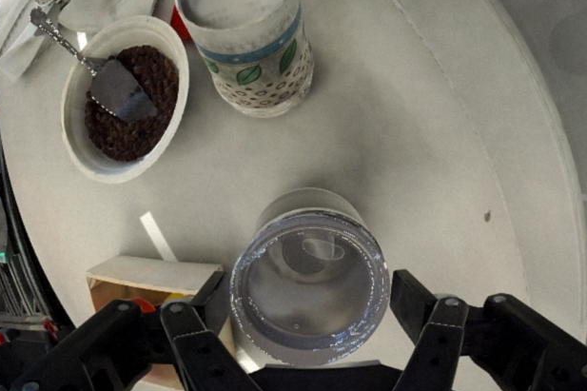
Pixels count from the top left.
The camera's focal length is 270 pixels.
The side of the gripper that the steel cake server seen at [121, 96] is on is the left.
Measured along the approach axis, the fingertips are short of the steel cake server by nine centimetres.
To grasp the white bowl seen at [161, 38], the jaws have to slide left.
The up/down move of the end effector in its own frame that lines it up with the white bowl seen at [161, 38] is seventeen centimetres up.
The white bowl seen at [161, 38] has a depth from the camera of twenty centimetres.
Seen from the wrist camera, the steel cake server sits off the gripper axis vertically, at thirteen centimetres up.
